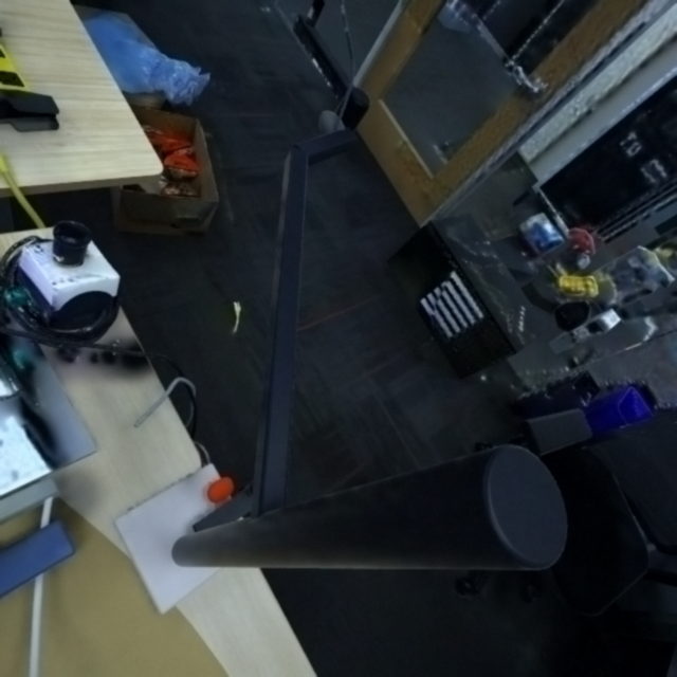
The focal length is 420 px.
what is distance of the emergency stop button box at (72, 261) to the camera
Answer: 49.0cm
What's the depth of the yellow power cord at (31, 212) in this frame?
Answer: 61.5cm
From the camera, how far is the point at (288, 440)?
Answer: 31.6cm
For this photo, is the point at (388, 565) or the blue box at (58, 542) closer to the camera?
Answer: the point at (388, 565)
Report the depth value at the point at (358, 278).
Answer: 210.6cm
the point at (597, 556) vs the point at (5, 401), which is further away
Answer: the point at (597, 556)
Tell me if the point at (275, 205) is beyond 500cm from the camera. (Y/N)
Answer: N
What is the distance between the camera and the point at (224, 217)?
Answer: 185.2cm
